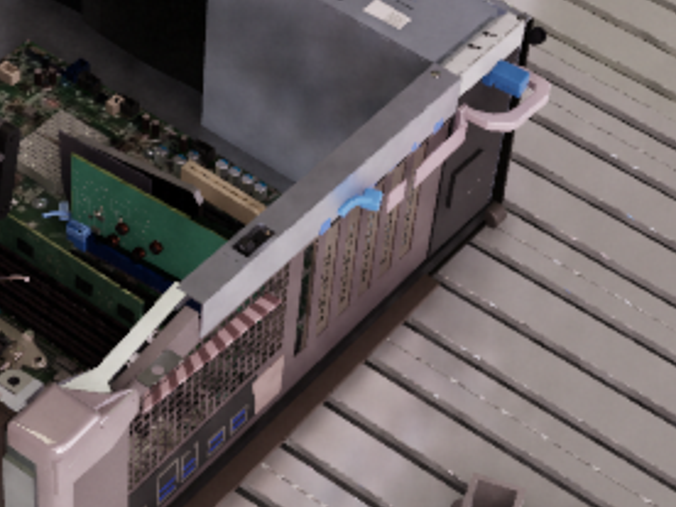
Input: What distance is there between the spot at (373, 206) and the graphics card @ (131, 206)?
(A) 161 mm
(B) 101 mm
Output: A
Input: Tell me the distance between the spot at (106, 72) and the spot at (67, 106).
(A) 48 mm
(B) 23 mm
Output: A
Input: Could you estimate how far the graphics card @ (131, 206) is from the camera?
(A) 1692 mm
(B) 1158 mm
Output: B
